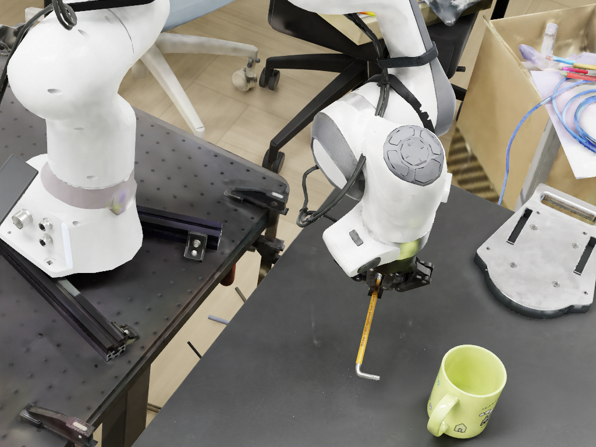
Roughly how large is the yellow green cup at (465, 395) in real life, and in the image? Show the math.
Real size: about 12.5 cm
Endpoints: (451, 436), (482, 347)
Apparent size = sqrt((482 - 451)^2 + (436 - 347)^2) = 94 px
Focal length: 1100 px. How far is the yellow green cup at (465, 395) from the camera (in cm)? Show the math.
Distance = focal length * real size / apparent size = 1100 * 12.5 / 94 = 146.3 cm
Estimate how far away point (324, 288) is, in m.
1.618
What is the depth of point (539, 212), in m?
1.775
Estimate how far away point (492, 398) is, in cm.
140.2
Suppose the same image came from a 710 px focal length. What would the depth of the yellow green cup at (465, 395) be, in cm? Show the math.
Distance = focal length * real size / apparent size = 710 * 12.5 / 94 = 94.4 cm
